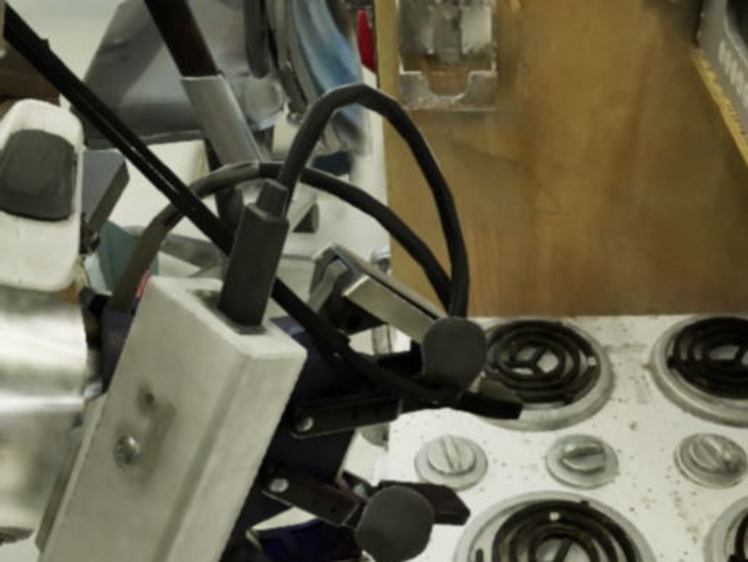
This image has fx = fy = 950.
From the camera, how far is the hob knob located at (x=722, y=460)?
approximately 677 millimetres
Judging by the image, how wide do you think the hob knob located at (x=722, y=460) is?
approximately 35 millimetres
